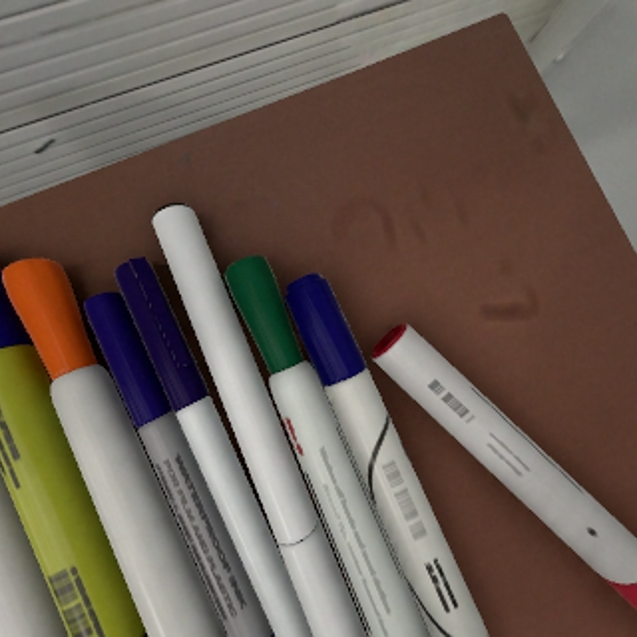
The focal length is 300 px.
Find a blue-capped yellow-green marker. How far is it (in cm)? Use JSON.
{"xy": [64, 498], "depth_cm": 8.2}
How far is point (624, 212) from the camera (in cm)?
46.5
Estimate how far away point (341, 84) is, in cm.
11.9
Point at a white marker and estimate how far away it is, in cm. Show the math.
Position in the image: (271, 472)
Endpoints: (235, 432), (276, 415)
Apparent size = sqrt((276 - 235)^2 + (432 - 415)^2) = 44 px
Actual size ≈ 1.3 cm
Depth = focal length * actual size / apparent size = 300 * 1.3 / 44 = 8.9 cm
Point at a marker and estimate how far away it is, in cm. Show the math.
Position in the image: (243, 273)
Endpoints: (242, 258), (285, 367)
Apparent size = sqrt((285 - 242)^2 + (367 - 258)^2) = 117 px
Actual size ≈ 3.7 cm
Depth = focal length * actual size / apparent size = 300 * 3.7 / 117 = 9.5 cm
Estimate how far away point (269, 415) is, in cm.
9.1
